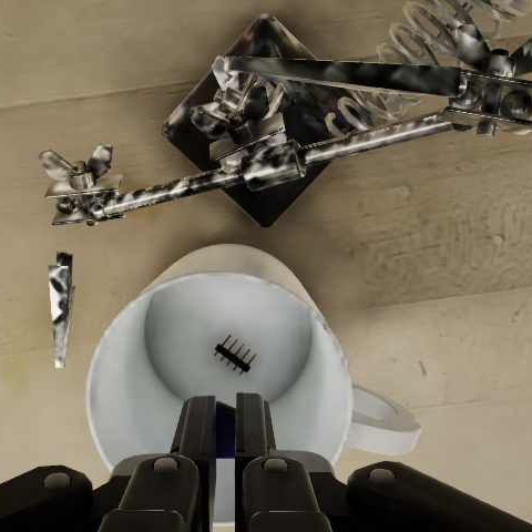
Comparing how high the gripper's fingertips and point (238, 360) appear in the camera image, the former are lower.
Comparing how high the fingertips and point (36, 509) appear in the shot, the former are higher.
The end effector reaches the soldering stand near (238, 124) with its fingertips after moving 0.1 inches to the right, 2.9 inches up and 1.1 inches forward.
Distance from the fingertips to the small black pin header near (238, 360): 3.4 inches.
